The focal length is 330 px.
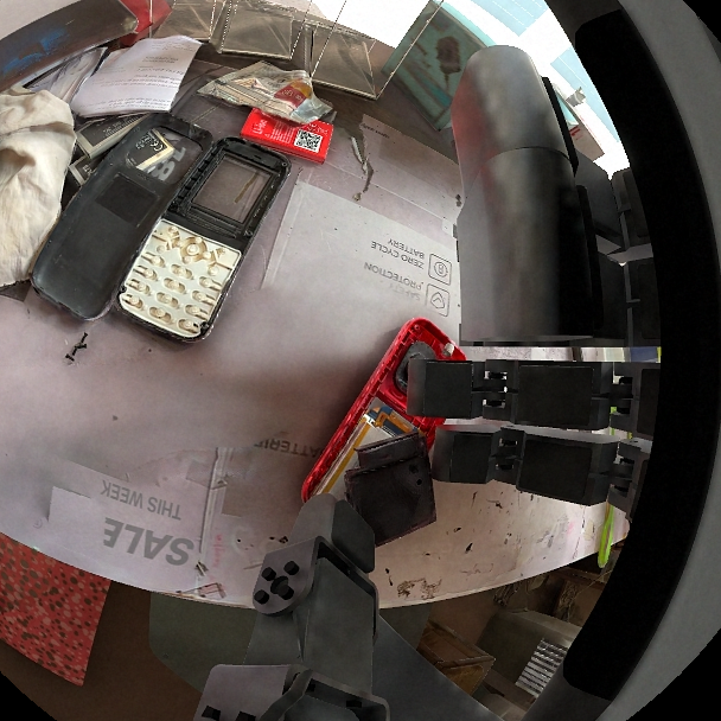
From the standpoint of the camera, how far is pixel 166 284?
0.124 m

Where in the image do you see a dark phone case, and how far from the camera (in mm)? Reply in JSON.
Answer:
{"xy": [125, 30], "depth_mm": 91}

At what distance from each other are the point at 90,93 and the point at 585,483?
12.23 inches

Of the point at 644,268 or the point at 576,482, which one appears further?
the point at 576,482

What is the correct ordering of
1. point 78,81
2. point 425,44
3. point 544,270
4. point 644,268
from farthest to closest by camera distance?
point 425,44 > point 78,81 > point 644,268 > point 544,270

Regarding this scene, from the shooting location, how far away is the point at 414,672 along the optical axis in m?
0.264

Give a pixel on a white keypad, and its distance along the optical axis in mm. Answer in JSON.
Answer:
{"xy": [173, 267], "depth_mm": 126}

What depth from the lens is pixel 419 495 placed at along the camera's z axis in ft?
0.435

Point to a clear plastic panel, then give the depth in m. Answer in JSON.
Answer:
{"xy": [259, 18], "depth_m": 0.126}

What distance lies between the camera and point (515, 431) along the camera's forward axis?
129mm

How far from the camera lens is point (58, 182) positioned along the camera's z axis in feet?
0.320

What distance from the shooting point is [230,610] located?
1.387 feet

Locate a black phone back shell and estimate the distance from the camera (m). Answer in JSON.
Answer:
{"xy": [80, 266], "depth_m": 0.106}

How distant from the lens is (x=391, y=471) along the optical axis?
12.8 cm

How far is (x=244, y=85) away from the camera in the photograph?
5.86 inches

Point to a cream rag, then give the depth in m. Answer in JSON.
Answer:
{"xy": [29, 161], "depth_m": 0.075}

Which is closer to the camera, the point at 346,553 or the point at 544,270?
the point at 544,270

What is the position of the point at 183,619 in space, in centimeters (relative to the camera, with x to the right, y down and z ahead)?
(-28.9, 45.2, 38.4)

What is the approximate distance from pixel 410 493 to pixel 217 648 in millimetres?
600

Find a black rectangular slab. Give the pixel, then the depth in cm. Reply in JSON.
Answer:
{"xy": [390, 511], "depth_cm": 12.6}

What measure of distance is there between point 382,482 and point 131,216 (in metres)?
0.164

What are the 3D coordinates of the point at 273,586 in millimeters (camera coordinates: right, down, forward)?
(-22, 62, 73)

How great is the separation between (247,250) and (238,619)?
60.0 centimetres
